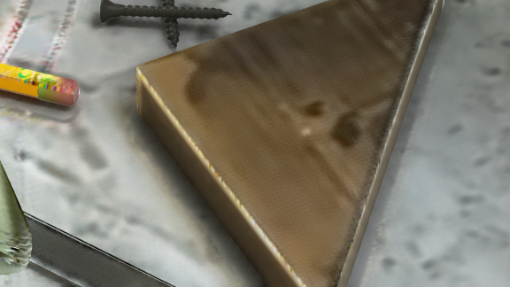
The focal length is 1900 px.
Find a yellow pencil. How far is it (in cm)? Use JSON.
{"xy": [52, 89], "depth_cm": 52.3}
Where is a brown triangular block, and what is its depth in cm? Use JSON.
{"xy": [303, 120], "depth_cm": 50.0}
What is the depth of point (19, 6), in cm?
55.6
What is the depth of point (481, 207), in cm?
50.4
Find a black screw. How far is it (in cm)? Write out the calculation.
Location: (147, 11)
Endpoints: (100, 10), (222, 10)
Span in the image = 222 - 100 = 122 px
Physical span ≈ 3.5 cm
Distance from the camera = focal length × physical span / span in the image = 1900 × 3.5 / 122 = 54.5 cm
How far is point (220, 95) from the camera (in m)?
0.506
